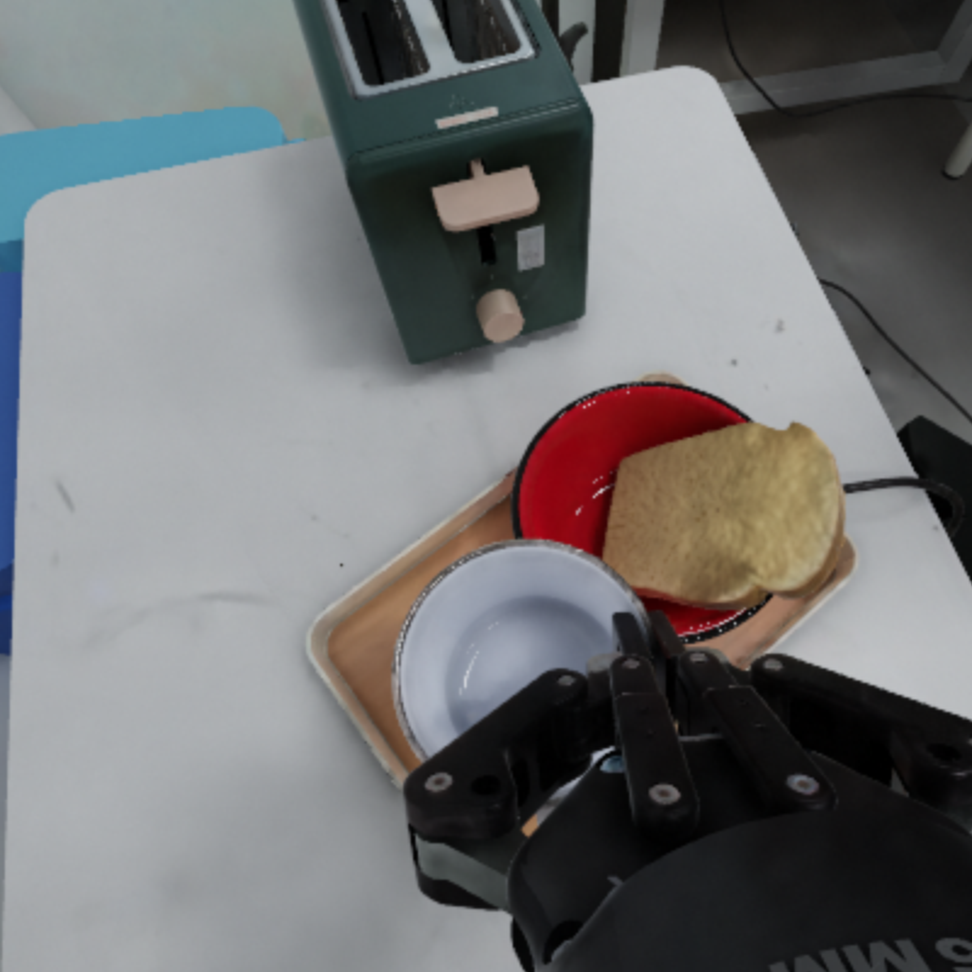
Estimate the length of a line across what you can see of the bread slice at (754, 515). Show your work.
True size ≈ 13.3 cm
Opposite edges: (607, 522), (845, 511)
Size in the image = √((845 - 607)² + (522 - 511)²) = 238 px
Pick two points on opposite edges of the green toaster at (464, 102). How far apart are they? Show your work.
True size ≈ 12.2 cm
Opposite edges: (335, 141), (570, 71)
Size in the image = √((570 - 335)² + (141 - 71)²) = 245 px
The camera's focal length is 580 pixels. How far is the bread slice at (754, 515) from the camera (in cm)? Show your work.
Distance = focal length × true size / size in the image = 580 × 13.3 / 238 = 32.4 cm
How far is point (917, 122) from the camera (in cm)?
122.3
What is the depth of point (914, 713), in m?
0.130
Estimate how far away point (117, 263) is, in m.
0.464
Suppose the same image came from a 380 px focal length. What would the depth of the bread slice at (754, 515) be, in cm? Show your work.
Distance = focal length × true size / size in the image = 380 × 13.3 / 238 = 21.2 cm
